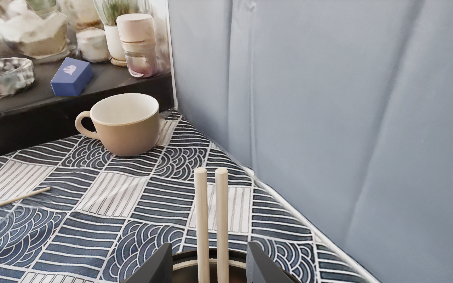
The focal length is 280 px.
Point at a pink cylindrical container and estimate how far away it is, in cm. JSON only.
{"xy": [136, 53], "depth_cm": 50.5}
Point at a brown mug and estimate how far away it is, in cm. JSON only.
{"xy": [133, 135], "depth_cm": 41.0}
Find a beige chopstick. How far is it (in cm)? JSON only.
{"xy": [224, 253], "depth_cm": 12.1}
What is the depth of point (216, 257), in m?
0.132
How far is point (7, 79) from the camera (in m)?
0.451
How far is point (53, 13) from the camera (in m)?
0.597
